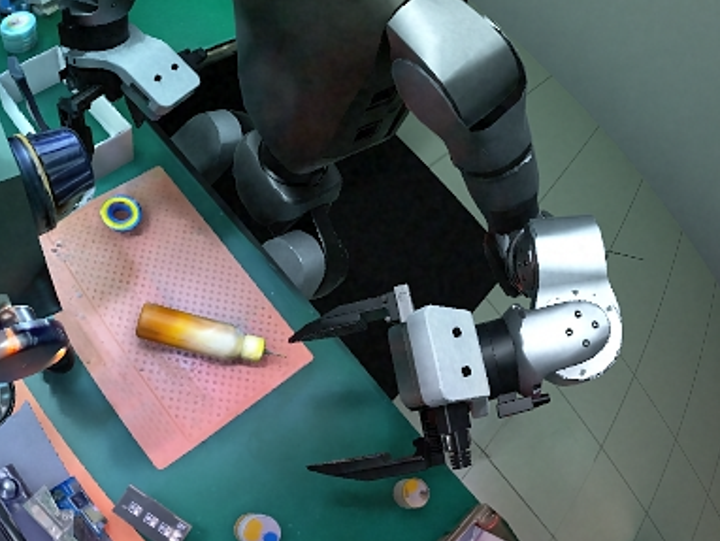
Question: distance camera the grey mat located at (32,466)
No need to be exact.
Answer: about 0.33 m

Question: I need to know: is the surface at (6,370) nearer the camera than the surface at (230,168) is?
Answer: yes

Question: What's the as-the-crow-flies distance from the surface at (29,283) to the grey mat located at (32,466)? No need to be exact.
Answer: about 0.22 m

Question: The surface at (36,65) to the surface at (27,317), how far? No need to be exact.
Answer: about 0.41 m

Question: Distance of the surface at (396,136) relative to the surface at (230,168)? No need to be exact.
Answer: about 1.21 m

Question: Give the 3D distance separating the surface at (342,196) and the surface at (6,370). No need to be exact.
Answer: about 1.41 m

